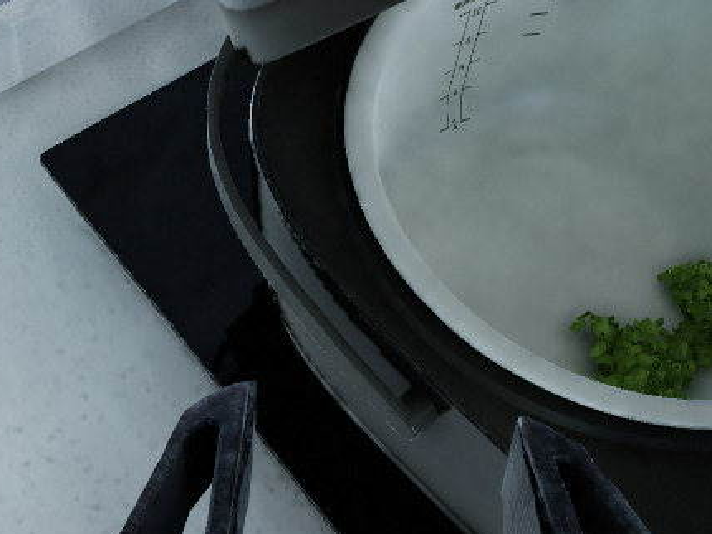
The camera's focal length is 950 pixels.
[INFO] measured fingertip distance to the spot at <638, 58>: 40 centimetres
